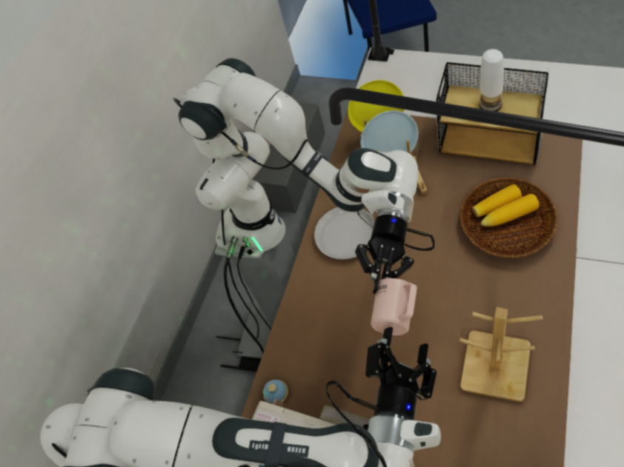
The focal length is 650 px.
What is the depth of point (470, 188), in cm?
200.5
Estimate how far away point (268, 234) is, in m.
2.01
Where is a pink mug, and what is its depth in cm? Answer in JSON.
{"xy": [393, 300], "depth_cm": 130.8}
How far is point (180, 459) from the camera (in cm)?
101.0
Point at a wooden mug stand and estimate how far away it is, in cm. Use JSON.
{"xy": [501, 356], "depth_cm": 155.9}
